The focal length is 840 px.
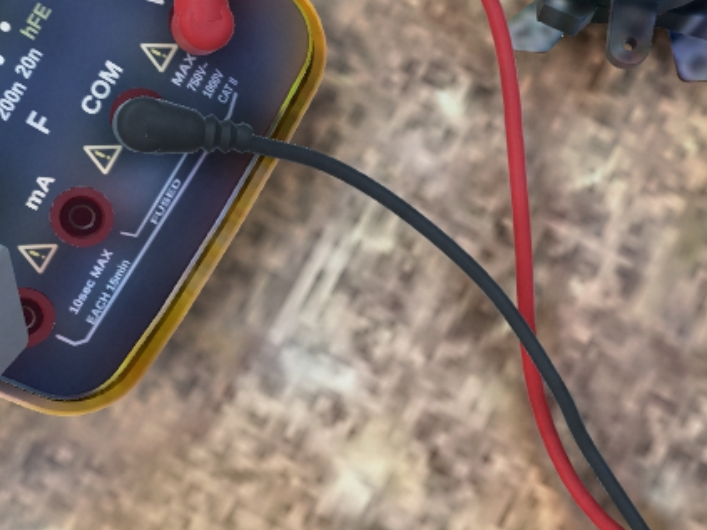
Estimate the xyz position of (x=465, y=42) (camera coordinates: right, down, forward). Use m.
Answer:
(0.023, -0.046, 0.171)

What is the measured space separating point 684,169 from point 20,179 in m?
0.123

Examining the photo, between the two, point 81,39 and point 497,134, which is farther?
point 497,134

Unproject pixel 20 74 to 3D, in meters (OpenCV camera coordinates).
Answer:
(-0.050, -0.029, 0.129)

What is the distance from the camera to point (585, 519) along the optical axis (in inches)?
6.32

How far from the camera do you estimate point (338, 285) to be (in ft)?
0.552

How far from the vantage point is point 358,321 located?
167 mm

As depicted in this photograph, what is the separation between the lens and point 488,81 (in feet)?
0.559

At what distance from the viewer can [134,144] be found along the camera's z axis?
12.5 cm

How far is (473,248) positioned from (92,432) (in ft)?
0.274

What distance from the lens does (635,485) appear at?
0.160 m

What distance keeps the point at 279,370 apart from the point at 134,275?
0.041 metres

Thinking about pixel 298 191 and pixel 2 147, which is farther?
pixel 298 191

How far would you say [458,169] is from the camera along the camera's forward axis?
0.554 feet

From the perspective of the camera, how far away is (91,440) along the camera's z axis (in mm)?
169

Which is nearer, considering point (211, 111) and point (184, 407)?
point (211, 111)

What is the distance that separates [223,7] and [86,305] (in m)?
0.051

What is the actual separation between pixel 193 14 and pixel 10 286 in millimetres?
59

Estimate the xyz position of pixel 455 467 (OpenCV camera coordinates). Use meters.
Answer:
(0.020, 0.039, 0.163)

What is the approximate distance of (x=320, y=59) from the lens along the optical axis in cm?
15.0

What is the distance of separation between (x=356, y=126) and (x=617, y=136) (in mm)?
53
